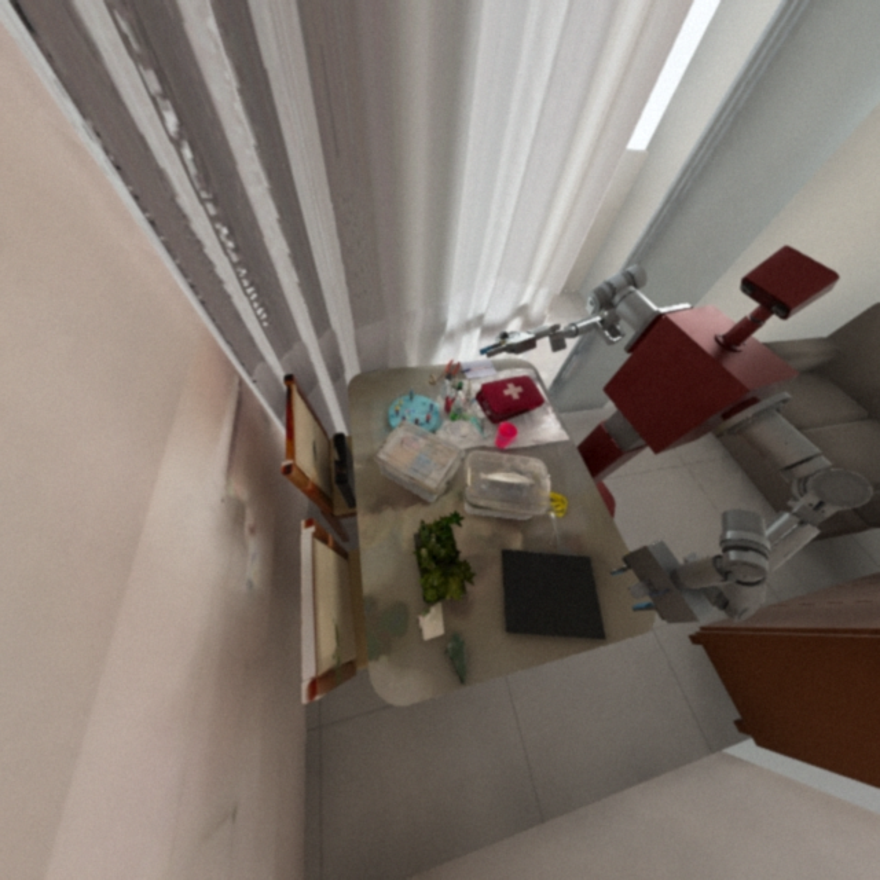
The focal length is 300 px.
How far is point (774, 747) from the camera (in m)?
1.184
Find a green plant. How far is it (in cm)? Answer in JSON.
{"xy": [439, 535], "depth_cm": 83.1}
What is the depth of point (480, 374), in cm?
126.7
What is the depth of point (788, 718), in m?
1.128
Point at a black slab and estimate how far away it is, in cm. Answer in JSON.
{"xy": [545, 604], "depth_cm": 81.8}
